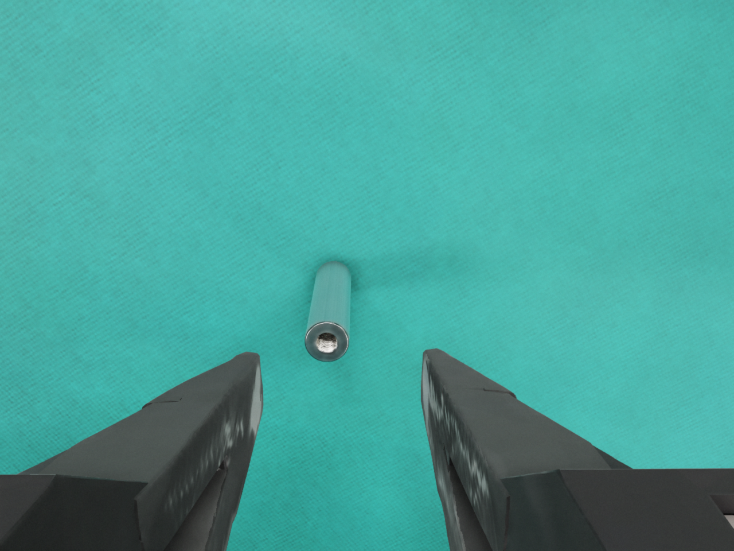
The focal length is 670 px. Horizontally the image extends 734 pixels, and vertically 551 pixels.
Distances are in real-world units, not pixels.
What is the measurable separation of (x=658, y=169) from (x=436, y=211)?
0.074 meters

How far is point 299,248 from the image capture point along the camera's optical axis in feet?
0.752

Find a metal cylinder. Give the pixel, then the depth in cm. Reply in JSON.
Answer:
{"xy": [332, 288], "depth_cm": 20.5}

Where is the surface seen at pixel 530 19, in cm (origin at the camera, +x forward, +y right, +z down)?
(20.6, 5.0, -7.8)

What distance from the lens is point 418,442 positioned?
0.255 m

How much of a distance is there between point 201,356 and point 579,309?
0.445ft

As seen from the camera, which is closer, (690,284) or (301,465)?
(690,284)

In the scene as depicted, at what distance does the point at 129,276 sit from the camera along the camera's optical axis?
232mm

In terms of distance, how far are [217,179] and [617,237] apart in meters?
0.136

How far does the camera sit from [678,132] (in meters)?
0.218

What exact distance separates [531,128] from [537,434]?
0.143m

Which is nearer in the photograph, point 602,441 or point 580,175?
point 580,175

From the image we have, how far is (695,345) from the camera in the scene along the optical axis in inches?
9.57

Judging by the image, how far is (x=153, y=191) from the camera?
22.2 cm

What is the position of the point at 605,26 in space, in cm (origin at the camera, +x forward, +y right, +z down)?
(20.7, 7.3, -7.6)

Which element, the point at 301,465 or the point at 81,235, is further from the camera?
the point at 301,465

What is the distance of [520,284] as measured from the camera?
234 millimetres

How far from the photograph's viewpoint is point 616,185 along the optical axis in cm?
22.3
